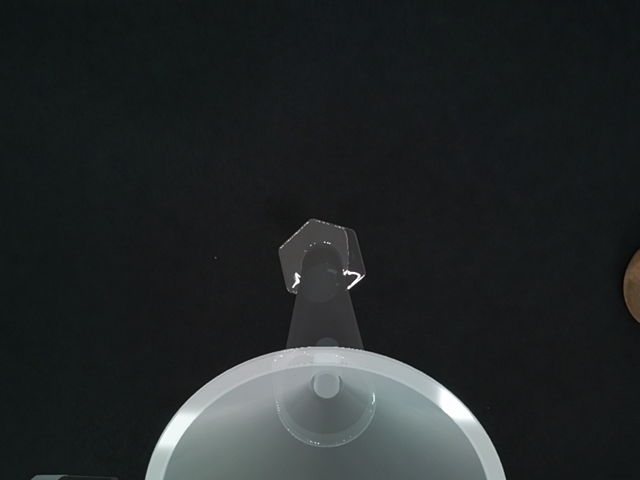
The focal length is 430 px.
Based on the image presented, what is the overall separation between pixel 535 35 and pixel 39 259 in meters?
0.380

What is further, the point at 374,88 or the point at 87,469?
the point at 87,469

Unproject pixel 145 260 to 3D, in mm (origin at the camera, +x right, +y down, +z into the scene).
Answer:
(-126, 15, 309)

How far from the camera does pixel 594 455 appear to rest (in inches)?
13.02

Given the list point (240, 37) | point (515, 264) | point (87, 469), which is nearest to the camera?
point (240, 37)

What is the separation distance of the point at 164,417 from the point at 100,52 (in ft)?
0.874

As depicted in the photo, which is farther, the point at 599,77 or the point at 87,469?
the point at 87,469

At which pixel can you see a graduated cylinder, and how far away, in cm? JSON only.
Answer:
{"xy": [325, 266], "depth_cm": 22.5}

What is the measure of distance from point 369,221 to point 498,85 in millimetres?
127

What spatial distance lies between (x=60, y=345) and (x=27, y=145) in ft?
0.480

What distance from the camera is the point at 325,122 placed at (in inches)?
11.61

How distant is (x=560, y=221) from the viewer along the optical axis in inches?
12.01

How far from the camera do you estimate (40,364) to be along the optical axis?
1.049 ft

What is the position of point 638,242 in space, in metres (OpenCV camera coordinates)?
(0.229, 0.002, 0.307)

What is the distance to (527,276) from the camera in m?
0.311

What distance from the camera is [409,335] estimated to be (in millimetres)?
317

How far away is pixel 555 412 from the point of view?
1.068 feet

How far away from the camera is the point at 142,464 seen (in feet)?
1.087
